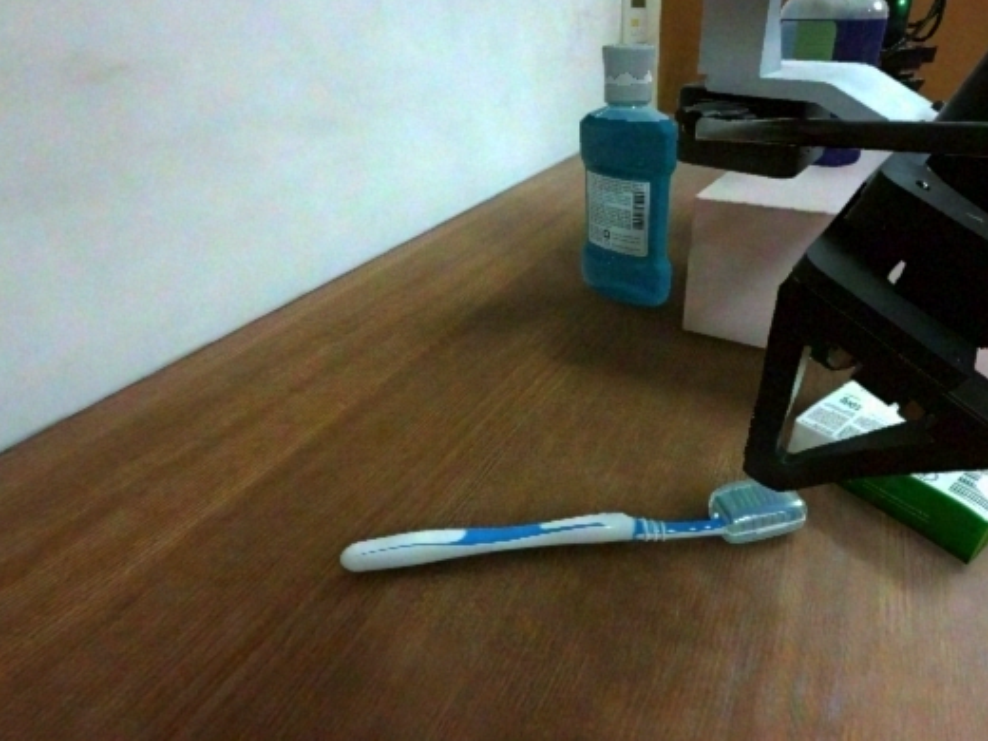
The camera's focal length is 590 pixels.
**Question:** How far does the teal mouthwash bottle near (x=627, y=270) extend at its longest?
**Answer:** 13.5 centimetres

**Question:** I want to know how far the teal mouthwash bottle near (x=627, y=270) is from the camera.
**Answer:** 43.0 centimetres

